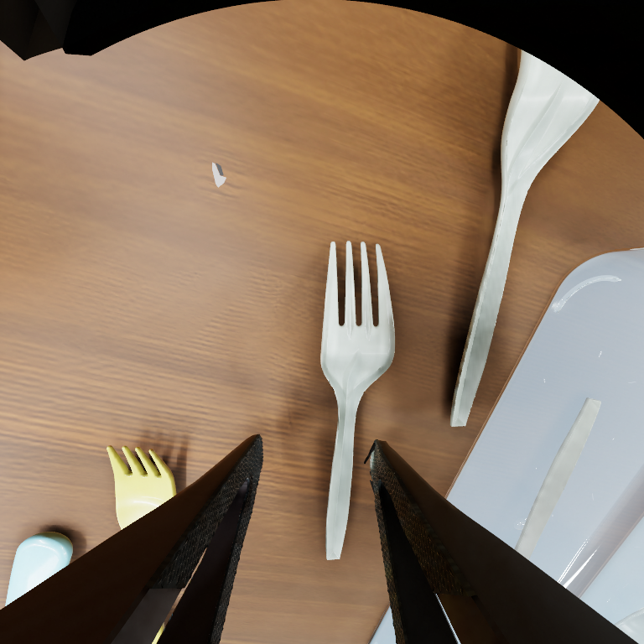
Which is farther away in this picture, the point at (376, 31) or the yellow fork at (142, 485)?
yellow fork at (142, 485)
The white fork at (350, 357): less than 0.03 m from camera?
no
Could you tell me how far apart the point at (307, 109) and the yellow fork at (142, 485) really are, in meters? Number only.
0.168
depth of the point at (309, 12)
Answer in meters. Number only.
0.070
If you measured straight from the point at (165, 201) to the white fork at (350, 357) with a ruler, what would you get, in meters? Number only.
0.086
